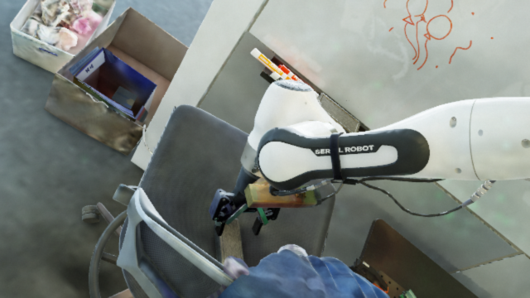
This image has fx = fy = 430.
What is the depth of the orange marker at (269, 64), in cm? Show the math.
Real size ≈ 10.2 cm
Edge pixels: (252, 50), (285, 77)
Size in the image = √((285 - 252)² + (77 - 50)²) = 43 px
Depth = focal length · real size / size in the image = 430 · 10.2 / 43 = 102.0 cm
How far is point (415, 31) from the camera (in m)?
0.875
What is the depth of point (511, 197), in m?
1.057
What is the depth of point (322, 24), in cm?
95.2
